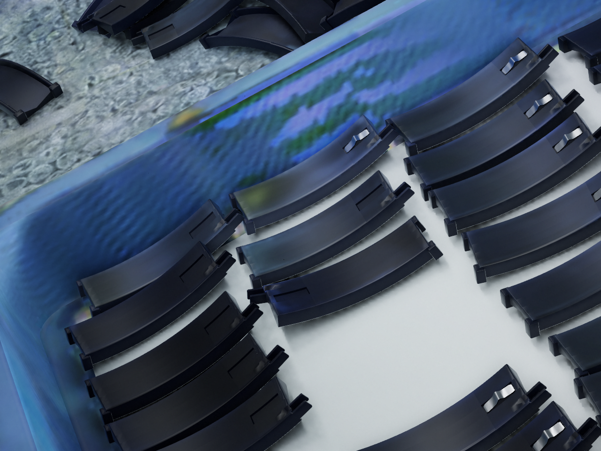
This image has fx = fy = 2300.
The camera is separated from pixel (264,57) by 83.9 cm.
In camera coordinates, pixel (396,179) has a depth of 72.9 cm.
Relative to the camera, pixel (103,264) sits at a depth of 75.1 cm.
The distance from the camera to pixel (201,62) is 85.5 cm.
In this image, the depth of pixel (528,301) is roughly 64.1 cm.
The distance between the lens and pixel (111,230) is 74.7 cm.
